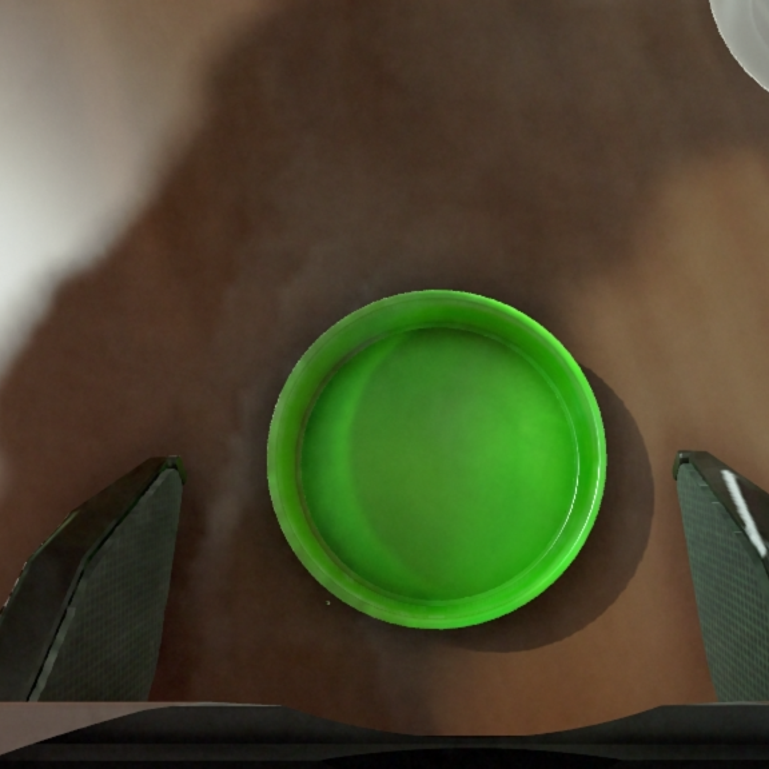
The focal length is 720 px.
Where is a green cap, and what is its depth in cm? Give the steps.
Position in the image: (433, 447)
Edge pixels: (267, 459), (606, 459)
Size in pixels = 606 − 267 = 339 px
Actual size ≈ 5.8 cm
Depth = focal length × actual size ÷ size in pixels = 720 × 5.8 ÷ 339 = 12.3 cm
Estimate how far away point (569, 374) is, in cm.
12.7
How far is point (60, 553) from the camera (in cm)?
9.0
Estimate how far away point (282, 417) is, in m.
0.124
